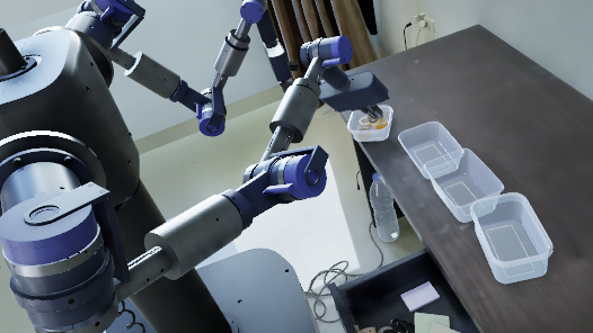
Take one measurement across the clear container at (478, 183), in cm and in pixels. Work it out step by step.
Real size ≈ 12.7 cm
Opposite edges: (440, 198), (484, 163)
Size in pixels = √((484 - 440)² + (198 - 163)²) = 56 px
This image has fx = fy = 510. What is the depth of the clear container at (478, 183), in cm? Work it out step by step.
Distance = focal length · real size / size in pixels = 510 · 12.7 / 56 = 115.7 cm
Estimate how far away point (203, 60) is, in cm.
281.7
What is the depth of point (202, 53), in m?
2.794
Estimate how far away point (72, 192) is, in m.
0.596
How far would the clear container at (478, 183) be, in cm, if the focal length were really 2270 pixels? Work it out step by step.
Distance = focal length · real size / size in pixels = 2270 · 12.7 / 56 = 514.8 cm
